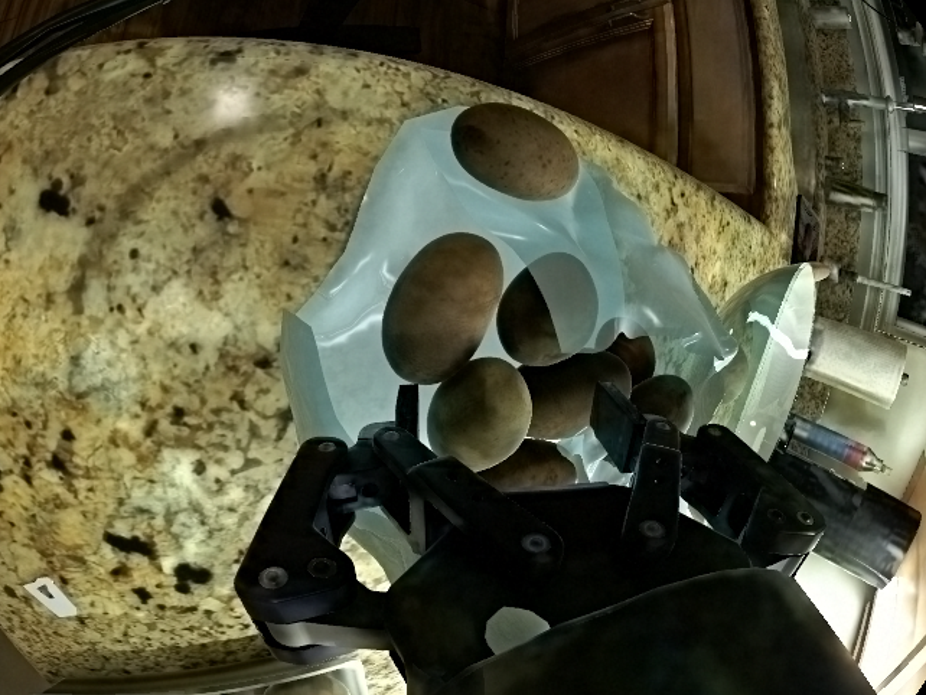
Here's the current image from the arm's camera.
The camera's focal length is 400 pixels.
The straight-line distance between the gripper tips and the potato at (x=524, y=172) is 9.9 centimeters.
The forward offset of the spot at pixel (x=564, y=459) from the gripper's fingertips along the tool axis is 4.2 centimeters.
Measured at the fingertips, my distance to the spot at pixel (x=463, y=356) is 2.5 centimeters.
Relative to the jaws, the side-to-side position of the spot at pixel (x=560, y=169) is 2.9 centimeters to the right.
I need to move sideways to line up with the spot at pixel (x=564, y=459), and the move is 5.0 centimeters to the right.
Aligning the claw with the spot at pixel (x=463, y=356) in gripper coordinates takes 1.8 centimeters to the left and 1.6 centimeters up.
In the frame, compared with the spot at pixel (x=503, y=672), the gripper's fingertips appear higher.
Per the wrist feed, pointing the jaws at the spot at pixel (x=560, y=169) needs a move up.
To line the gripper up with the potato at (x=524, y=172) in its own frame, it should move 1.0 centimeters to the right and 9.5 centimeters up.
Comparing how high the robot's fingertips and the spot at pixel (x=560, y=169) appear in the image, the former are lower.
